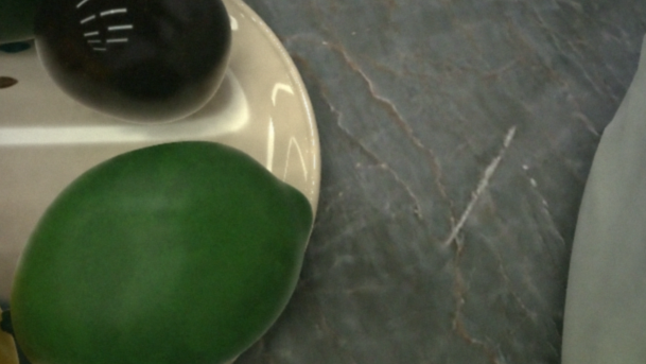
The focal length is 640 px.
The distance between the lens and the large green fruit at 179,280 is 6 inches.
The distance between the lens and pixel 65,241 is 6 inches.
The distance between the lens and pixel 267,189 is 6 inches.
The distance between the lens and pixel 166,214 is 6 inches.
The distance between the lens and pixel 252,143 is 9 inches.
The distance between the lens and pixel 356,250 is 9 inches.
Straight-line distance, pixel 356,250 to the large green fruit at 179,280: 4 inches.
